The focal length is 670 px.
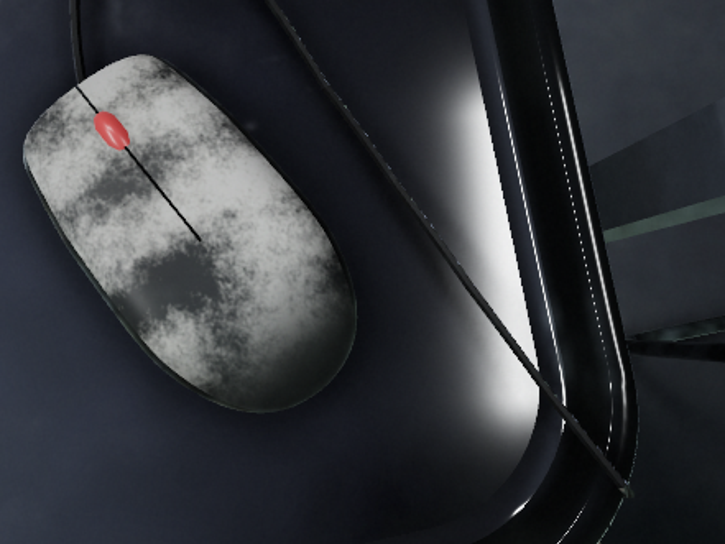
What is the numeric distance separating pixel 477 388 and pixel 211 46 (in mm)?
131

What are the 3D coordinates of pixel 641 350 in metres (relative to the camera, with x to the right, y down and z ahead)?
(0.354, 0.100, 0.865)

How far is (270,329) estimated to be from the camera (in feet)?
0.543

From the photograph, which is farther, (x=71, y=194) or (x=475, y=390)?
(x=475, y=390)

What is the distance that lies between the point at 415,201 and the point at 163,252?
0.264 ft

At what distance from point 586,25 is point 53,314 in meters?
1.005

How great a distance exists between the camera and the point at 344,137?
205mm

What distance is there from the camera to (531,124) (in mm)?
205

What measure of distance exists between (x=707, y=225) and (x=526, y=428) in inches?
37.02

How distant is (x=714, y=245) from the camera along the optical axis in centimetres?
101.4

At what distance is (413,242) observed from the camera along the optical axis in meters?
0.205

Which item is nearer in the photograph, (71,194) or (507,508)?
(71,194)

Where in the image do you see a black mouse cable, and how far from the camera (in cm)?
[436,239], 19.5 cm

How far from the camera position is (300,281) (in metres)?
0.166

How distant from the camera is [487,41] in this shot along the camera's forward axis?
21.2cm

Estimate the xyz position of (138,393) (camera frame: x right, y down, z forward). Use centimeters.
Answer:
(-6.4, 3.5, 19.1)

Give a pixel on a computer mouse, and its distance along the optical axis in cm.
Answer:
(143, 199), 16.3 cm

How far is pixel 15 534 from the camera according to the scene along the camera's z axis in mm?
184

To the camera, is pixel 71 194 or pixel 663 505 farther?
pixel 663 505
